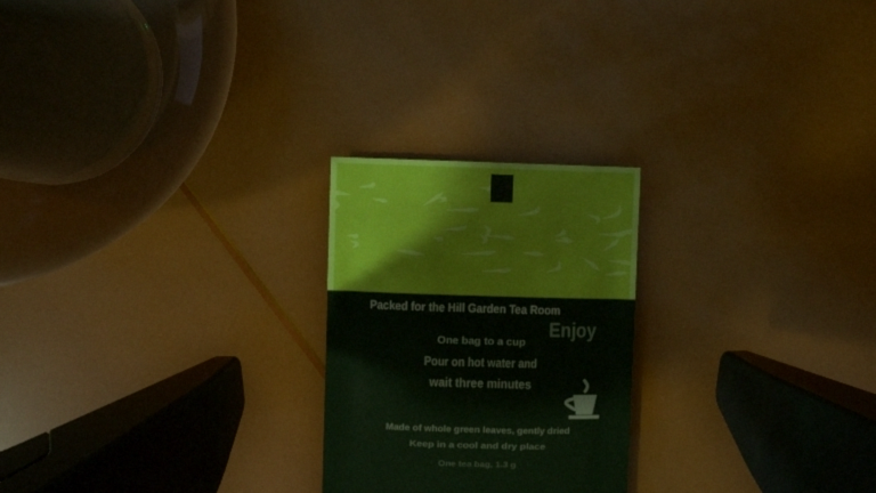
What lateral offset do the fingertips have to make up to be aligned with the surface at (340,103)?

left 2.8 cm

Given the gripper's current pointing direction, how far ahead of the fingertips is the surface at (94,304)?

2.2 cm

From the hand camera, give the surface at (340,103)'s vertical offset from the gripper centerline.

up 4.8 cm

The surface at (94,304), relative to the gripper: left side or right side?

left

